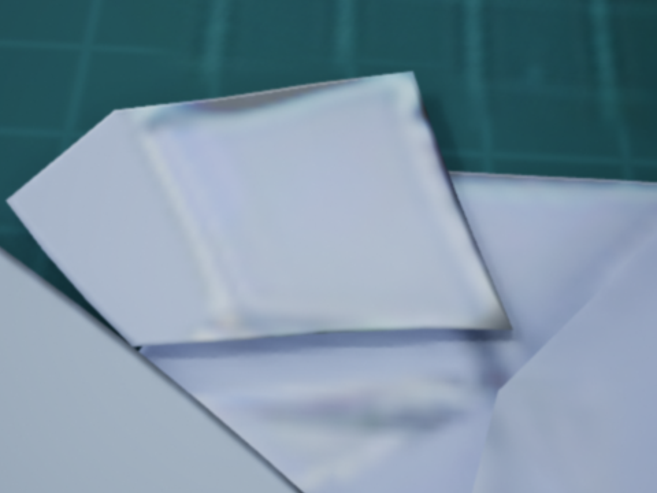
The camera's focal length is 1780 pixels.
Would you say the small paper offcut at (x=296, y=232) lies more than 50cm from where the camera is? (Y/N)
N
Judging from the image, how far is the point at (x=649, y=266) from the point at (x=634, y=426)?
Roughly 3.6cm in a straight line.
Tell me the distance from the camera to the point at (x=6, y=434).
26.7cm or so.
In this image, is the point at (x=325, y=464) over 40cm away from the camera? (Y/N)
N
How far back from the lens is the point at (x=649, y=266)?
It's roughly 29.9cm from the lens.
